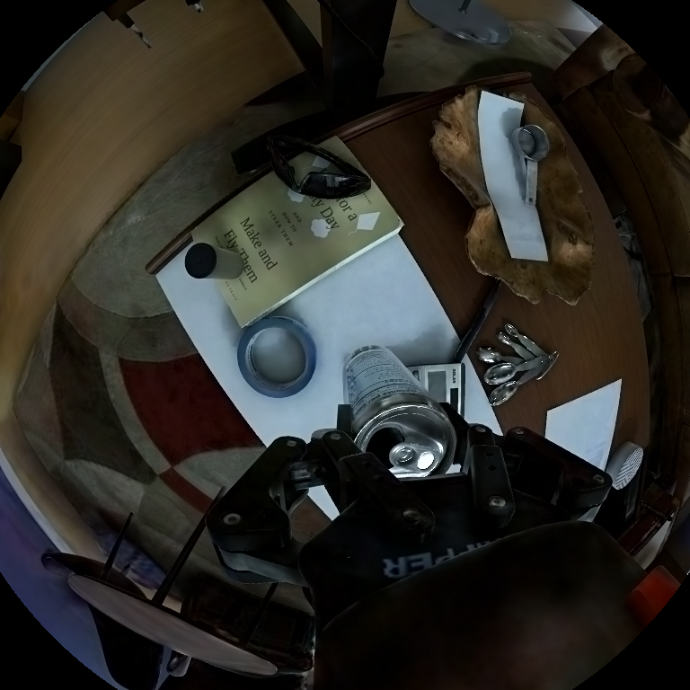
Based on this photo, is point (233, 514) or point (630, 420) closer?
point (233, 514)

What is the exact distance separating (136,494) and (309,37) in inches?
69.21

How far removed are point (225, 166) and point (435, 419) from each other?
85.2cm

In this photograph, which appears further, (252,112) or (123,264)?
(123,264)

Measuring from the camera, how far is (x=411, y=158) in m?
0.30

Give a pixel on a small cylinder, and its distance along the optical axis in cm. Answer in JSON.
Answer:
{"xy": [207, 263], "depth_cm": 21.4}

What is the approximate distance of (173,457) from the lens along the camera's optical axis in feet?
2.66

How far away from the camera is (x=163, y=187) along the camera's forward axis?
656 millimetres

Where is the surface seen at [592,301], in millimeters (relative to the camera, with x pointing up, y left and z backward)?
(71, -403, -336)

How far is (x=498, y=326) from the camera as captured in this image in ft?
1.12

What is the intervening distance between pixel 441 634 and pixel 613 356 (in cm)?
57.9

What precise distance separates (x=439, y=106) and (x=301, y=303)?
345 mm

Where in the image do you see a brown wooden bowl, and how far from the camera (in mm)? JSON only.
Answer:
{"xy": [568, 240], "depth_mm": 277}

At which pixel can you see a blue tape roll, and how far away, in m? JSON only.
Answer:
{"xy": [243, 347], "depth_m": 0.316}

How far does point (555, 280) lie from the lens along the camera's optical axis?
0.979 feet

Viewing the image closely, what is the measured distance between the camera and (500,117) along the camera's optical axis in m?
0.26

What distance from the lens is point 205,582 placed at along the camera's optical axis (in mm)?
877

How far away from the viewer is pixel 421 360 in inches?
13.65

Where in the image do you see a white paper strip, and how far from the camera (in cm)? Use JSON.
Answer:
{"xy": [502, 183], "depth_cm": 29.7}

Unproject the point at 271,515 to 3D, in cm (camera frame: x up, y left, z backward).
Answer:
(-4.8, 2.1, -6.9)

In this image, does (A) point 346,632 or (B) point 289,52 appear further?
(B) point 289,52
